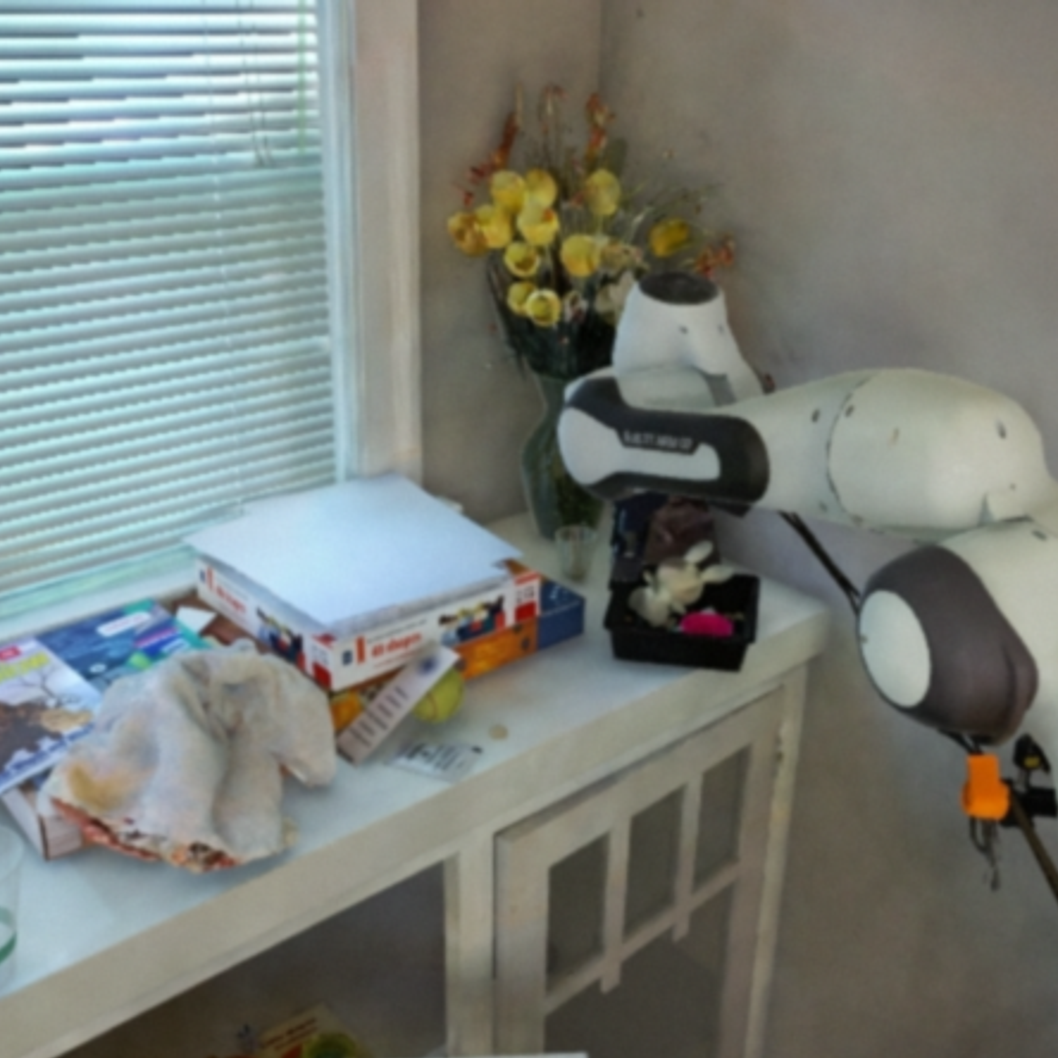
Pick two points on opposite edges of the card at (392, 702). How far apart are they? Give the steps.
Actual span ≈ 15.0 cm
Edges: (343, 757), (445, 646)
Span in the image = sqrt((445 - 343)^2 + (757 - 646)^2) = 151 px
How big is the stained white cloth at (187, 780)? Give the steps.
Actual span ≈ 19.9 cm
Edges: (143, 860), (258, 653)
Span in the image = sqrt((258 - 143)^2 + (860 - 653)^2) = 237 px
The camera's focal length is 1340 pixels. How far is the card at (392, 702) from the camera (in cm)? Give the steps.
Depth = focal length * actual span / span in the image = 1340 * 15.0 / 151 = 133.1 cm
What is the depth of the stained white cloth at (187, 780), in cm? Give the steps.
Depth = focal length * actual span / span in the image = 1340 * 19.9 / 237 = 112.5 cm
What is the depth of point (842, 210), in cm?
151.2
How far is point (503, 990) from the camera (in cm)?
147.3
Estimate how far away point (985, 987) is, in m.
1.675
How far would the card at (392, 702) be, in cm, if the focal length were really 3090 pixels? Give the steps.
Depth = focal length * actual span / span in the image = 3090 * 15.0 / 151 = 307.0 cm
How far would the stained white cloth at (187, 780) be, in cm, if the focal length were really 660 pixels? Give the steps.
Depth = focal length * actual span / span in the image = 660 * 19.9 / 237 = 55.4 cm
